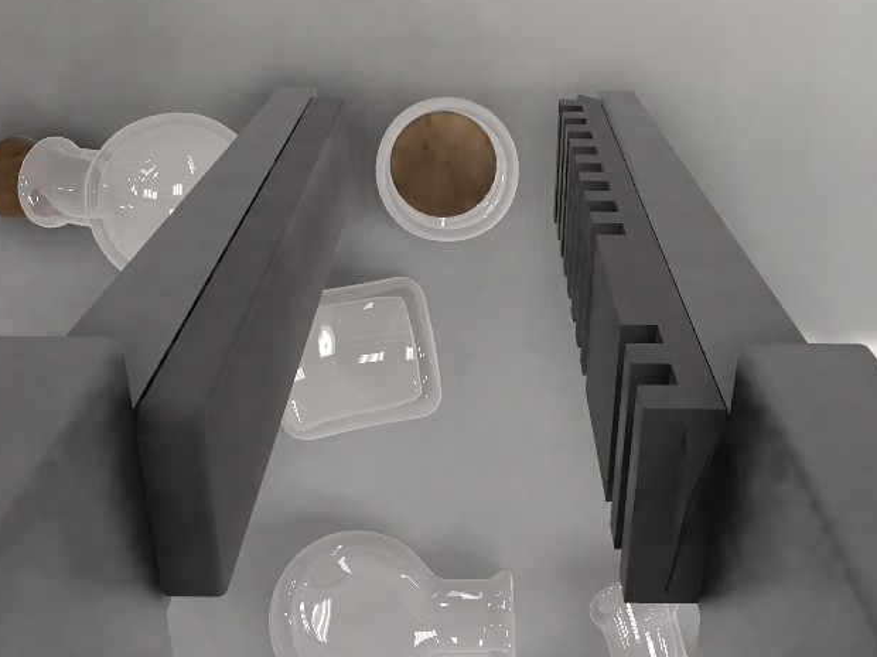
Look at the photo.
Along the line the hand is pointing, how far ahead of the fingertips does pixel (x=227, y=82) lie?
1.6cm

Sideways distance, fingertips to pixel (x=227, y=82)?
left: 2.6cm

